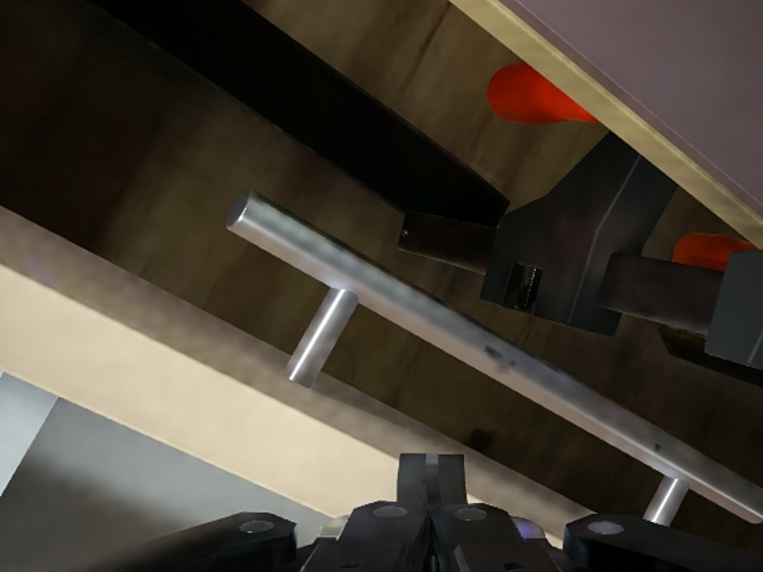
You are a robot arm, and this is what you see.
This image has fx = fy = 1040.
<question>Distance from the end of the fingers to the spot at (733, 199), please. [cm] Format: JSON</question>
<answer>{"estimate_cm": 13}</answer>
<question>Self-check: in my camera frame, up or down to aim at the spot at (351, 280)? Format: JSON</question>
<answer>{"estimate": "up"}</answer>
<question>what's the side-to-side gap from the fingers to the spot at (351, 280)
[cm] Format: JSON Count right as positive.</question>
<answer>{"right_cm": -2}</answer>
